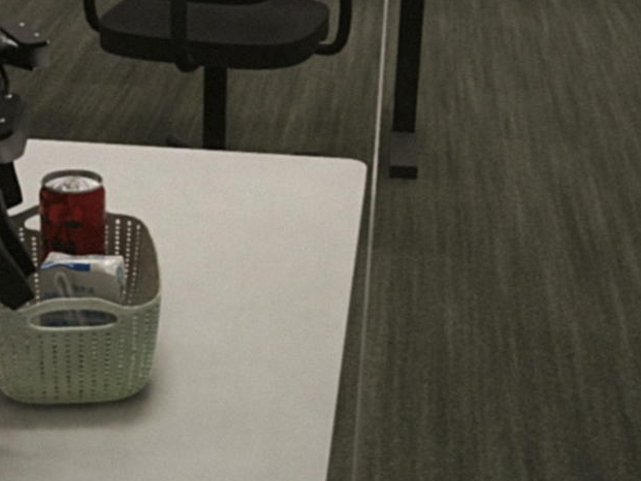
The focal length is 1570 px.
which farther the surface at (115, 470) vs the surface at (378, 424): surface at (378, 424)
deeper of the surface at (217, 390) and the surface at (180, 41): surface at (180, 41)
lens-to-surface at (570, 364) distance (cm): 305
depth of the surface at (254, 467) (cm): 120
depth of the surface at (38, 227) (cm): 162
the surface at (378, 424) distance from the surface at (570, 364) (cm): 46
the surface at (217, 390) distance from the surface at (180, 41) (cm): 201
